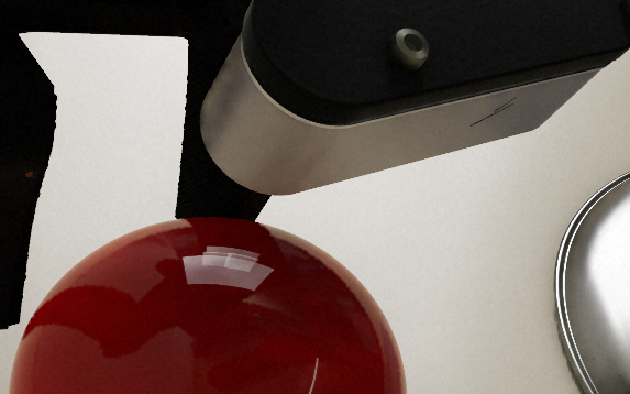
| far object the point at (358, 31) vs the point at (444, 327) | The point at (444, 327). |
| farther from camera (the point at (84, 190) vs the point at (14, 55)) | The point at (84, 190). |
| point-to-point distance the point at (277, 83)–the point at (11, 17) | 7 cm. |
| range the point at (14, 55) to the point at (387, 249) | 17 cm. |
